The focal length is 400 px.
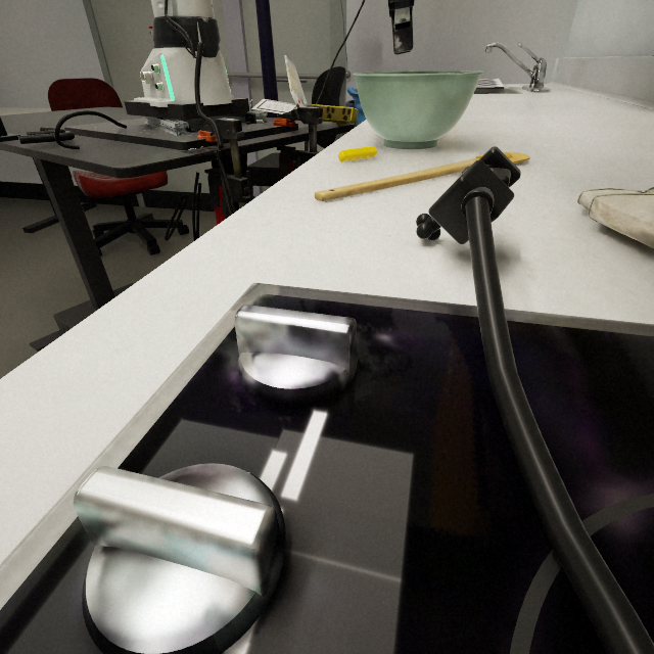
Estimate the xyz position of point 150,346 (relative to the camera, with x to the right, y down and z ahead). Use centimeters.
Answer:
(-7.6, 0.9, 17.2)

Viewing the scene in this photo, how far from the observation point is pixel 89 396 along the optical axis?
146 millimetres

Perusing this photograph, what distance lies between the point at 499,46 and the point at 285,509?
182.1cm

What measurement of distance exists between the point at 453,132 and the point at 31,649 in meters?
0.752

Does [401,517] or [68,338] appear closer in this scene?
[401,517]

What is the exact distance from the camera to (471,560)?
90 millimetres

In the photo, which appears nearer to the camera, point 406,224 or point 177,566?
point 177,566

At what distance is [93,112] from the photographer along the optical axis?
2.371 feet

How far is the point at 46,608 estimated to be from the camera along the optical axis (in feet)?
0.276

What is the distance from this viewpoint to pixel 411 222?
298 millimetres

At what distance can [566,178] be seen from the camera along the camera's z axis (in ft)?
1.307

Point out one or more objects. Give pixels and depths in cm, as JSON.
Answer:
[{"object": "hob knob", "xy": [277, 372], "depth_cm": 13.4}, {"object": "green bowl", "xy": [431, 104], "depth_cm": 48.1}, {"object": "beige folded cloth", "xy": [617, 211], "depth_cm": 25.2}, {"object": "yellow utensil", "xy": [432, 173], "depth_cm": 40.1}]

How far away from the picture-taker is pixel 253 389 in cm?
13.4

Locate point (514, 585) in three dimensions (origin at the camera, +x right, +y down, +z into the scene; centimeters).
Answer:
(4.0, 5.6, 8.6)

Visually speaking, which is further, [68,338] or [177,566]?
[68,338]

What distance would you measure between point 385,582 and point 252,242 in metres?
0.224

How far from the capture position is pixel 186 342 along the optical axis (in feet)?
0.570

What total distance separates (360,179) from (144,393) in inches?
13.08
